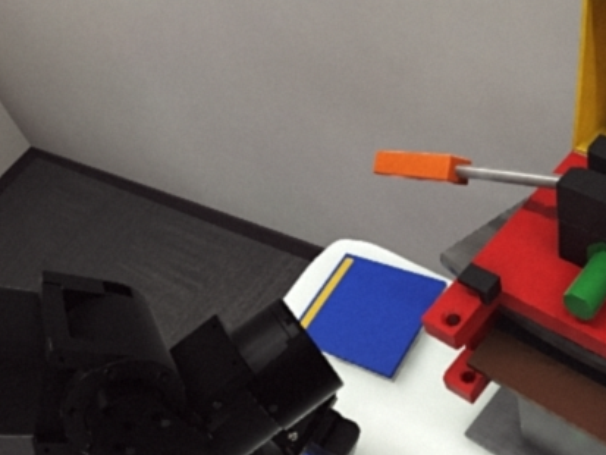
### The surface at (600,156) — depth?
22.6 cm.

### Looking at this photo, is the surface at (533,109) or the orange-handled rod at (418,165) farther from where the picture was taken?
The surface at (533,109).

### Given the surface at (420,25) and the green cylinder at (603,272), return the one farther from the camera.
The surface at (420,25).

### does the surface at (141,366) exceed 44 cm in distance from the camera
(yes/no)
No.

### Camera distance of the surface at (228,209)?
179.7 cm.

### What's the extra depth of the surface at (420,372) beyond the surface at (584,270)?
26.0 cm.

